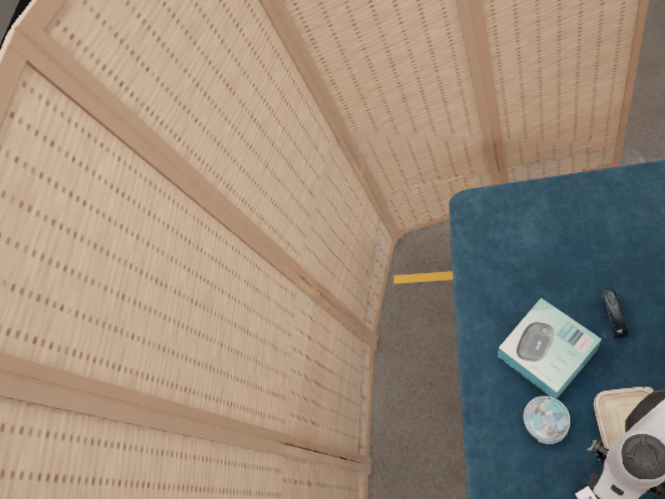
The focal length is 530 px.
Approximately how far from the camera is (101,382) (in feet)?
2.88

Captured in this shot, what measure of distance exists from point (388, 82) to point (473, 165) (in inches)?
23.99

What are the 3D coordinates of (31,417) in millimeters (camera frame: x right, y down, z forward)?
(-423, 236, 758)

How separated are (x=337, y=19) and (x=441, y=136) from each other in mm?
644

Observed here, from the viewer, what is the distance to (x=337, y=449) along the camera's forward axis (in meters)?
1.76

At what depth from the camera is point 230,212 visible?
4.288ft

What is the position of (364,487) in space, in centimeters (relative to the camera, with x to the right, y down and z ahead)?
(12.1, 88.1, 196.1)

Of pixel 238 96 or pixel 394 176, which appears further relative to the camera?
pixel 394 176

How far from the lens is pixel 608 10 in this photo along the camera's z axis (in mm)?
1510

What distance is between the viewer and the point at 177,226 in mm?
1127

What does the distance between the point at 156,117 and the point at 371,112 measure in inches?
31.71

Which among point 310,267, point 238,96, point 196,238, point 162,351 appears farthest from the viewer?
point 310,267

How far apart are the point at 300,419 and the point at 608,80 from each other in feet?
4.89

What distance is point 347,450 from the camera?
1857mm

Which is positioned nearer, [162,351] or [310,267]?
[162,351]

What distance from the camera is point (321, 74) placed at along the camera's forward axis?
60.02 inches

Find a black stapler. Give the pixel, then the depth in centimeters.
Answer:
(619, 331), 125.8 centimeters

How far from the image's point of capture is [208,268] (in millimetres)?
1212
